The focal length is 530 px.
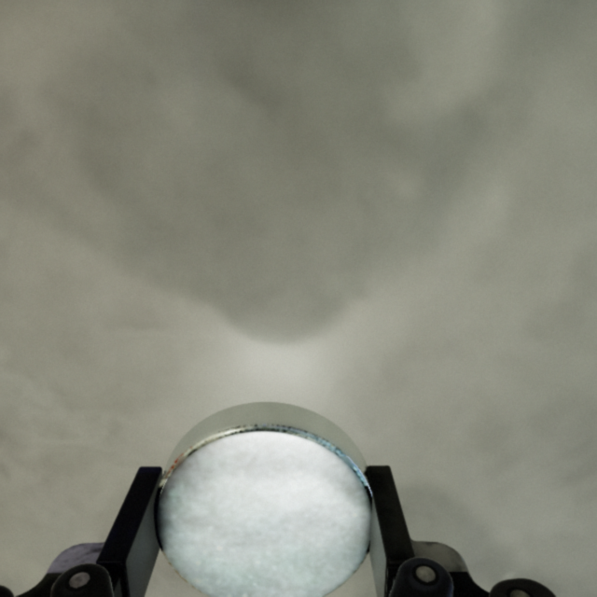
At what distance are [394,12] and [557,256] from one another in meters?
0.13

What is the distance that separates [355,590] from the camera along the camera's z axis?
0.29m

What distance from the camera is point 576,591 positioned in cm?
29.4

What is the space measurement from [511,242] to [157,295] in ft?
0.53

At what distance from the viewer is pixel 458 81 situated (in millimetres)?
217

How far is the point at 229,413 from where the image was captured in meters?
0.15

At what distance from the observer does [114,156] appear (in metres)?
0.22

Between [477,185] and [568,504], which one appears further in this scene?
[568,504]

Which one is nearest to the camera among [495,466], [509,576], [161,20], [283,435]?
[283,435]

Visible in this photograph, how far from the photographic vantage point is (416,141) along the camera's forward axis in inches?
8.80

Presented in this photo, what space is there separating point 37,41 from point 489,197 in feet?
0.65

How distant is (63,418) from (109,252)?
8.8cm

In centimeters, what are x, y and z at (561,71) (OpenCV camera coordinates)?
(10.8, -9.3, 21.6)

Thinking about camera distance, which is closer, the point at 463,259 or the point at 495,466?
the point at 463,259

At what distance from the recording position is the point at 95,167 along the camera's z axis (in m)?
0.23

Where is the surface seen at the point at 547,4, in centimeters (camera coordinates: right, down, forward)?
(9.9, -11.7, 20.9)

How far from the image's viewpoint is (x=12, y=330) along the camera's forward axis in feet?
0.81

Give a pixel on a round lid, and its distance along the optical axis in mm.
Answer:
(215, 516), 147 mm
